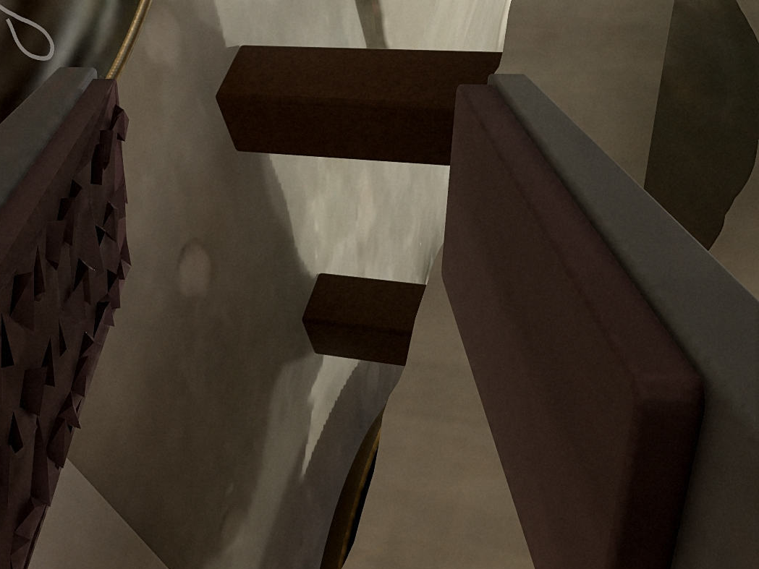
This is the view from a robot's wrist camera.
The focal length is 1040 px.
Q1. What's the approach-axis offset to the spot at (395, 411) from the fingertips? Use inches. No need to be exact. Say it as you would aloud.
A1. Eight inches.

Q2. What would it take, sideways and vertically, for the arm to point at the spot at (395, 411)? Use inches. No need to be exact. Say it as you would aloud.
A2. One inch to the right / six inches down.

